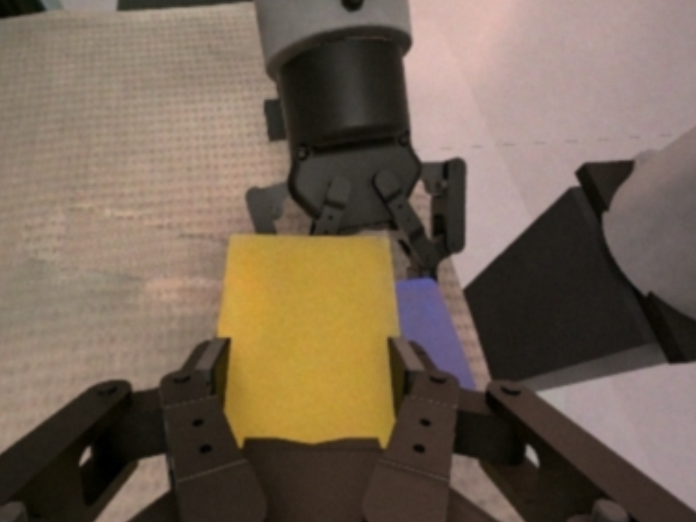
Operator: Who's farther from the camera here, pixel (427,412) or pixel (300,255)?
Robot: Pixel (300,255).
Operator: please estimate depth for pixel (104,439)
Robot: Roughly 9.3 centimetres.
Operator: Checking: how far is pixel (396,93) from my camera right now?
Robot: Close to 20.6 centimetres.
Operator: How much farther from the camera is pixel (231,299) than pixel (141,421)?
Robot: Roughly 4.7 centimetres farther from the camera.
Operator: Camera-to-pixel (693,238) range?
Robot: Pixel (693,238) sits about 26.8 centimetres away.
